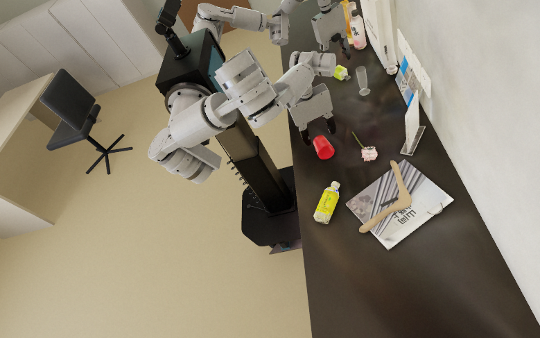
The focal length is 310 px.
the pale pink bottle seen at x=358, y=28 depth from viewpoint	163.4 centimetres
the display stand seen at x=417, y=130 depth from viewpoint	127.8 centimetres
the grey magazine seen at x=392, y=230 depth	105.3 centimetres
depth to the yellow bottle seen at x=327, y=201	118.5 centimetres
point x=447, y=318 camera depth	88.5 centimetres
